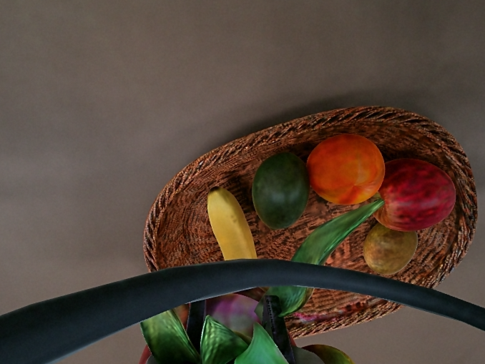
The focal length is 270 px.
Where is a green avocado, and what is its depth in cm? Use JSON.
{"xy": [280, 198], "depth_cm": 25.4}
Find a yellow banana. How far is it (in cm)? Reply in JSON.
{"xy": [238, 234], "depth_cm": 28.3}
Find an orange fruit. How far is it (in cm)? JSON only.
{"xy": [331, 174], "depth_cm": 24.0}
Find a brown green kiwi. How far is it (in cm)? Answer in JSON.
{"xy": [382, 248], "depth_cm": 28.9}
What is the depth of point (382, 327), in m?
0.395
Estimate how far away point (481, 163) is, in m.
0.324
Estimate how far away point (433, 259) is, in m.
0.296
